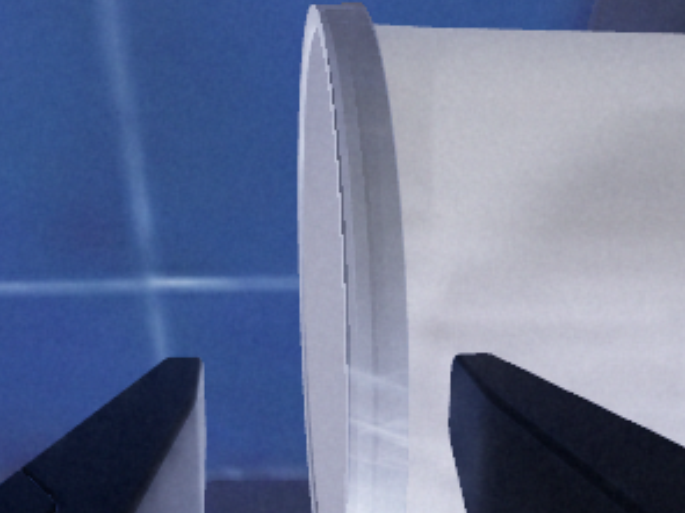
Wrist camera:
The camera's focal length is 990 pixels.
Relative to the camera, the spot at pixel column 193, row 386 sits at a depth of 97 mm.
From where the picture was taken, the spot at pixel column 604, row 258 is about 149 mm away.
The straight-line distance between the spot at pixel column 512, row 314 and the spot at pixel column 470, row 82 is 39 mm.
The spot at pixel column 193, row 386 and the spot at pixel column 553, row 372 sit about 68 mm from each other.
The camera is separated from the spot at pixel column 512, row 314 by 147 mm.
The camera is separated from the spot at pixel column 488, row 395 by 97 mm.
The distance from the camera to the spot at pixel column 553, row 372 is 148 mm.
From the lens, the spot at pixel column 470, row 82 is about 161 mm away.
